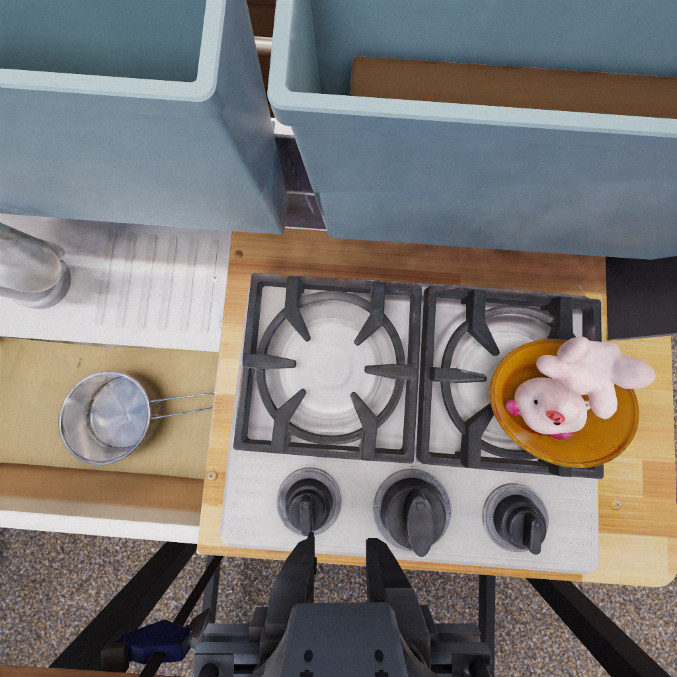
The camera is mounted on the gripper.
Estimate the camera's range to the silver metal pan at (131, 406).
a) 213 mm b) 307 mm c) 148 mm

b)

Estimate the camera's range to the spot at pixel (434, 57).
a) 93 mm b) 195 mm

a)

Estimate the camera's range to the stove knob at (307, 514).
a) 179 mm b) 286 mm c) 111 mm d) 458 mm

a)

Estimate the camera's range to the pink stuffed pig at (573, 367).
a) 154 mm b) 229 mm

a)

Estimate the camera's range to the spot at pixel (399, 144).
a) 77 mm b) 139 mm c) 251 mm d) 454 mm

a)

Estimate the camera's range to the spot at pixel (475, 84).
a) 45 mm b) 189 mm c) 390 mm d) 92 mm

d)

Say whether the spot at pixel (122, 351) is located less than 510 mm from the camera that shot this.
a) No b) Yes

b)

